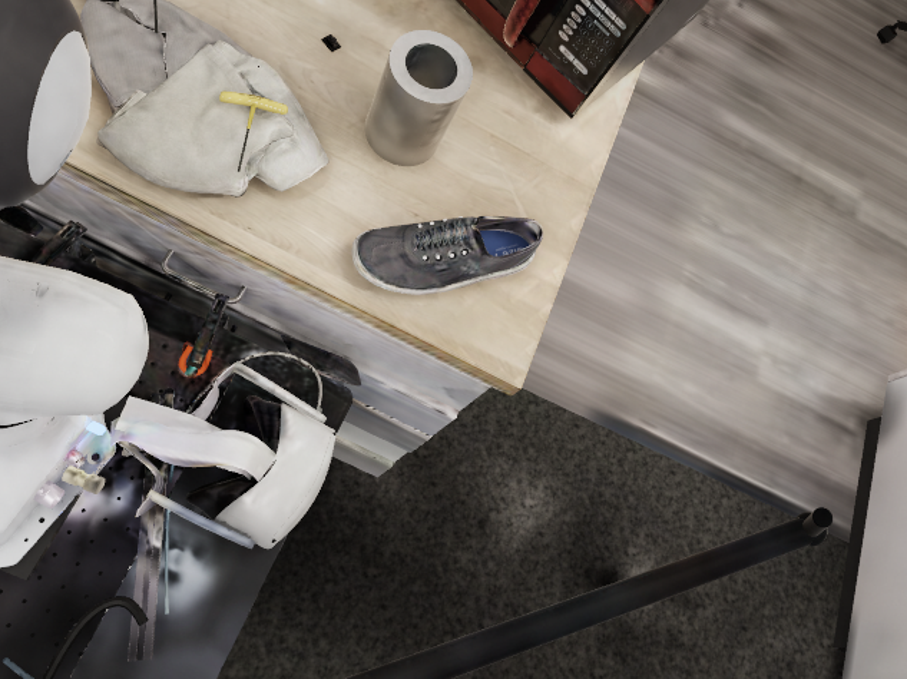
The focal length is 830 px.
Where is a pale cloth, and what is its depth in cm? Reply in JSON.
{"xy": [178, 125], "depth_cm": 94.8}
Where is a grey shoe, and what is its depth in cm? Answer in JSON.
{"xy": [512, 241], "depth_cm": 107.0}
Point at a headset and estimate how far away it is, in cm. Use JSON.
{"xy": [235, 502], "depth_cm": 89.3}
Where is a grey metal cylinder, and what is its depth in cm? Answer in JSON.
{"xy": [410, 128], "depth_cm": 99.6}
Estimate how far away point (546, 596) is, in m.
1.79
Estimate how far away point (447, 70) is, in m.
1.00
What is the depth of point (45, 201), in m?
1.07
